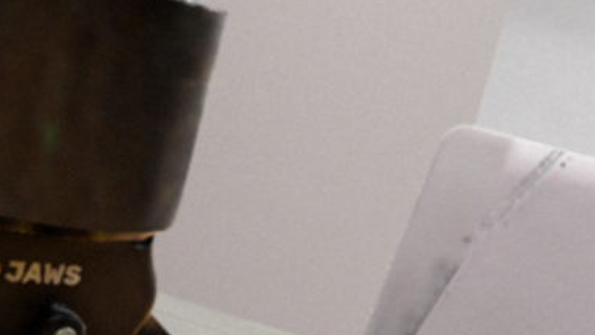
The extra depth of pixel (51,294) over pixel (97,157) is 3 cm.
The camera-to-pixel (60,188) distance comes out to 21 cm.
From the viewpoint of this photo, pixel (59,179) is 21 cm away.
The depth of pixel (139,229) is 23 cm.
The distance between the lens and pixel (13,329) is 24 cm.
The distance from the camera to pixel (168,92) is 22 cm.
